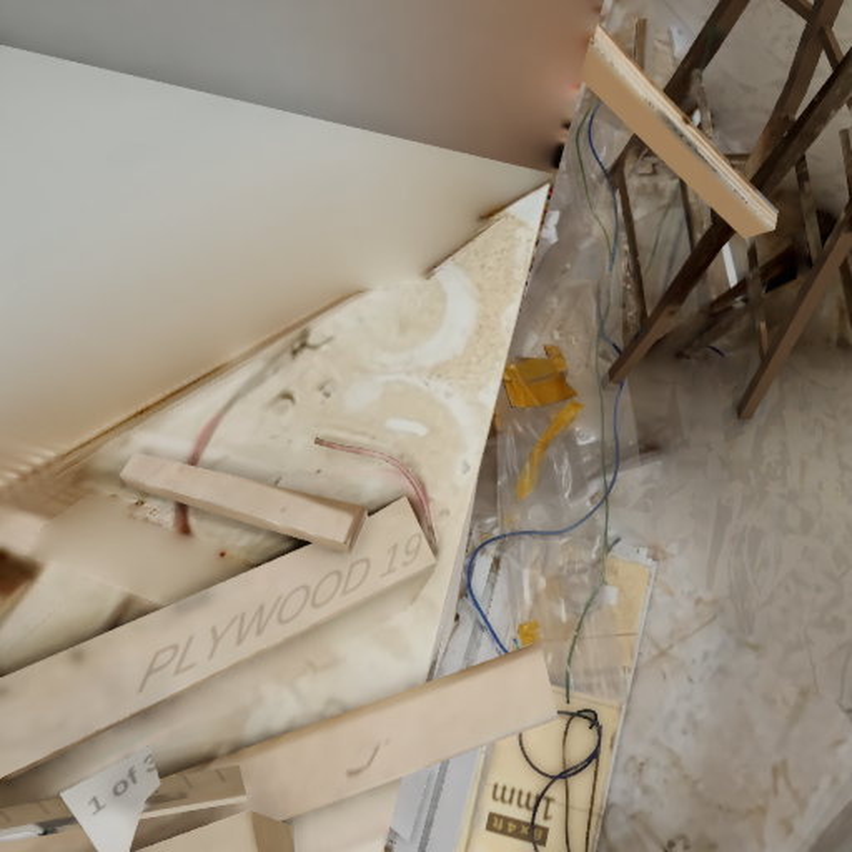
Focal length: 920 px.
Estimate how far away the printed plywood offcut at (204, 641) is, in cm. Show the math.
True size ≈ 5.2 cm
Edge pixels: (183, 599), (220, 673)
Size in pixels = √((220 − 183)² + (673 − 599)²) = 83 px
Depth = focal length × true size ÷ size in pixels = 920 × 5.2 ÷ 83 = 57.6 cm
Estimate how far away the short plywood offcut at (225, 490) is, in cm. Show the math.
True size ≈ 16.4 cm
Edge pixels: (128, 461), (360, 531)
Size in pixels = √((360 − 128)² + (531 − 461)²) = 242 px
Depth = focal length × true size ÷ size in pixels = 920 × 16.4 ÷ 242 = 62.3 cm
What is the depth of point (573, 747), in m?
1.805
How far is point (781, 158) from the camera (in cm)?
143.5
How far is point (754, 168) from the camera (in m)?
1.898
